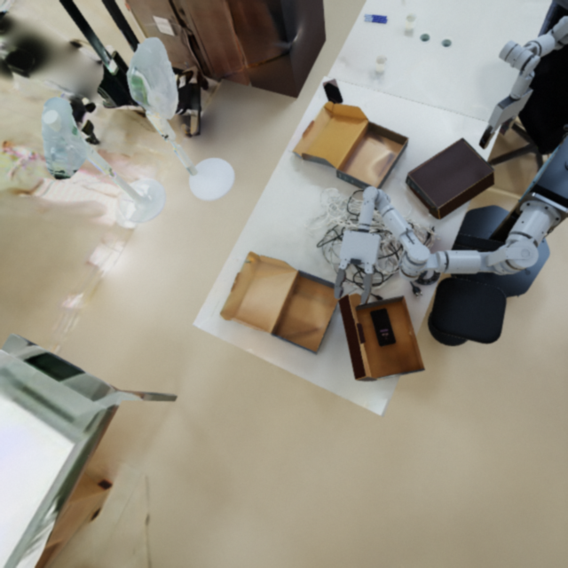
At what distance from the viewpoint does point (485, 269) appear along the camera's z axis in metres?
1.702

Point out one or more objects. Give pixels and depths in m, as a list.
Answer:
- black smartphone (386, 332): 1.973 m
- open cardboard box (407, 352): 1.945 m

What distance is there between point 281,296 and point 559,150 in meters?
1.287

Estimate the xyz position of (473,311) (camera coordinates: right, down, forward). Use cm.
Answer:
(100.1, 14.8, 223.9)

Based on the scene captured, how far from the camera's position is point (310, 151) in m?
2.307

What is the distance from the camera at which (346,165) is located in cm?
225.5

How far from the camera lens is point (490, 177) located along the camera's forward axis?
205.3cm

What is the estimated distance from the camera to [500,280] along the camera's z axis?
96.49 inches

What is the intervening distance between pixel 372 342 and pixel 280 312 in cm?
45.3

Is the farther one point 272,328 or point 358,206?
point 358,206

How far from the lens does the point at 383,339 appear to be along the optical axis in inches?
77.41

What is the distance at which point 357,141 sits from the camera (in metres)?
2.231

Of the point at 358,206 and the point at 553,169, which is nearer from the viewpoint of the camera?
the point at 553,169

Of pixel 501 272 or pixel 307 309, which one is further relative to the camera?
pixel 307 309

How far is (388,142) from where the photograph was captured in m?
2.256

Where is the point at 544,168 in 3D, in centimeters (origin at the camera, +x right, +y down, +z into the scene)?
(103.9, -46.2, 169.0)

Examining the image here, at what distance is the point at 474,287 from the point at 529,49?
114.1 cm

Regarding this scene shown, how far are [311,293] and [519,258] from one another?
2.994 feet
